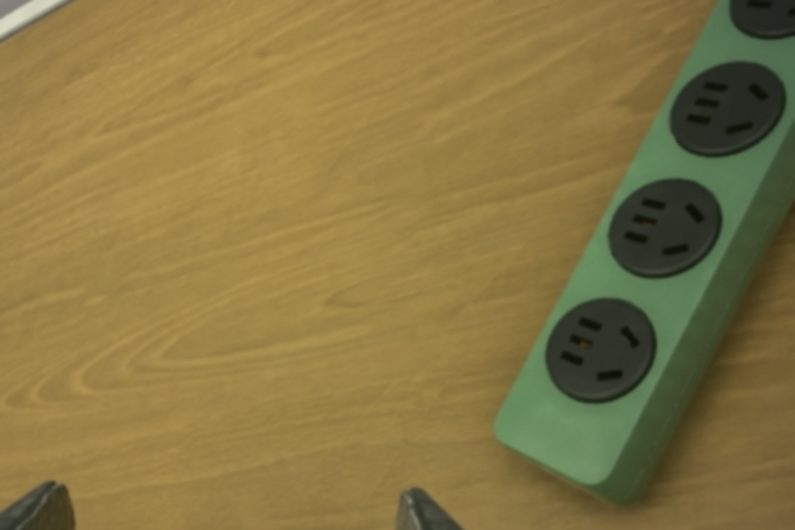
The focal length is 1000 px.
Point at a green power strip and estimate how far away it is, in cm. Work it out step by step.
Pixel: (685, 176)
Edges: (615, 193), (758, 269)
Span in pixels = sqrt((758 - 615)^2 + (269 - 193)^2) = 162 px
Actual span ≈ 5.1 cm
Depth = focal length * actual span / span in pixels = 1000 * 5.1 / 162 = 31.5 cm
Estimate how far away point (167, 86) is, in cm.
59.6
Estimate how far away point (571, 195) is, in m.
0.387
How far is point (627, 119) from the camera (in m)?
0.386
